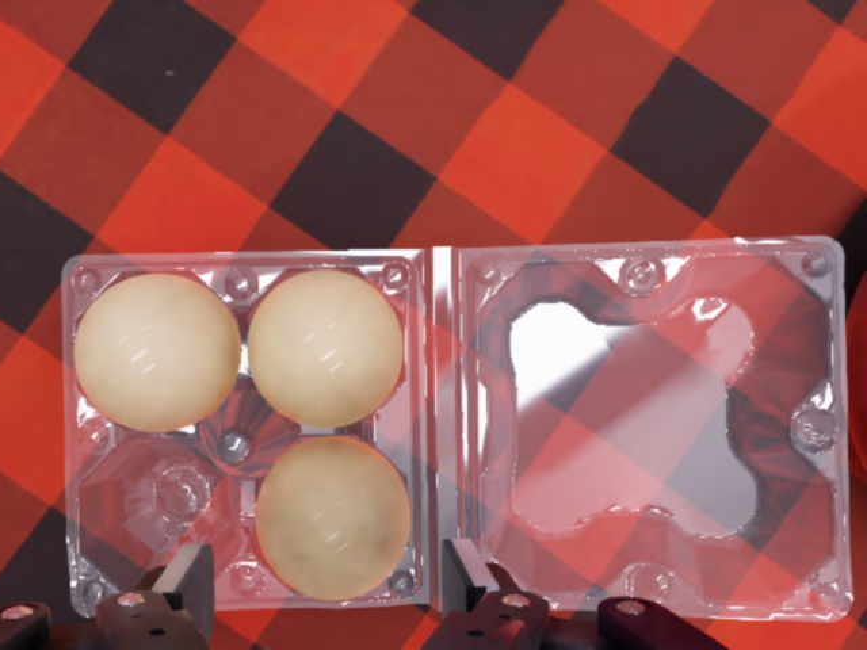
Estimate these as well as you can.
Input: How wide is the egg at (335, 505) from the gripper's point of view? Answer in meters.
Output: Something like 0.042 m.
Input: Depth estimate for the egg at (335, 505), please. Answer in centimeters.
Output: Maybe 20.1 cm.
